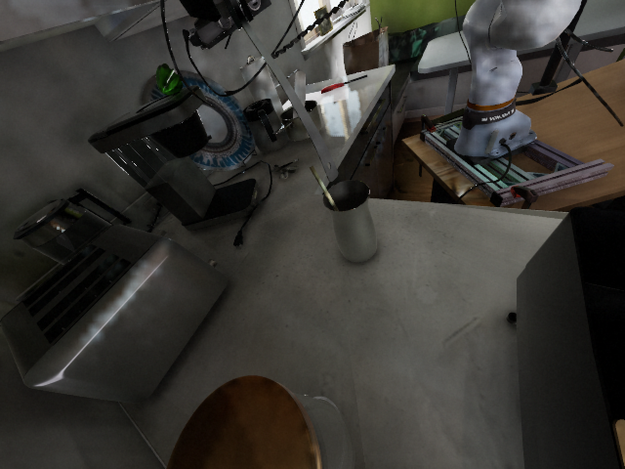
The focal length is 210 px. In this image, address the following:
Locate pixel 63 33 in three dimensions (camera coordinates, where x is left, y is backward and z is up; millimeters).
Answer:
(709, -598, 573)

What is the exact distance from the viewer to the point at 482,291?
350 millimetres

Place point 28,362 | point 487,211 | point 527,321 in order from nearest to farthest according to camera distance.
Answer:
1. point 527,321
2. point 28,362
3. point 487,211

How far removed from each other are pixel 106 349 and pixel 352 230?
0.438 m

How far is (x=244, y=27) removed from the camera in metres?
0.261

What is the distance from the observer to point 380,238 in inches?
18.85

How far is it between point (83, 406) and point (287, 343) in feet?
1.182

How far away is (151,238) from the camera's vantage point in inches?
15.53

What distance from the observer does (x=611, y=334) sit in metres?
0.194

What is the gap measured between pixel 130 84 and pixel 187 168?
1.300ft

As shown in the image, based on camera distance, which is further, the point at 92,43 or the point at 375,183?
the point at 375,183

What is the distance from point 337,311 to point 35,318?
0.509 metres

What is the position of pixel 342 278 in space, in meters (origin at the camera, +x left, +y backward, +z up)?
(-0.063, -0.444, -0.094)

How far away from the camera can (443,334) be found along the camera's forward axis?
1.080ft

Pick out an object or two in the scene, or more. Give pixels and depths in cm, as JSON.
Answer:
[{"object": "cocktail shaker", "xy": [348, 223], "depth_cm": 36.9}, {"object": "coffee machine", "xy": [158, 148], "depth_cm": 58.6}, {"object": "steel toaster", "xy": [161, 296], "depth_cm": 38.6}]

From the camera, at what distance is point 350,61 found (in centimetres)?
137.4

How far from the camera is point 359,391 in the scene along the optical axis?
31.6 cm
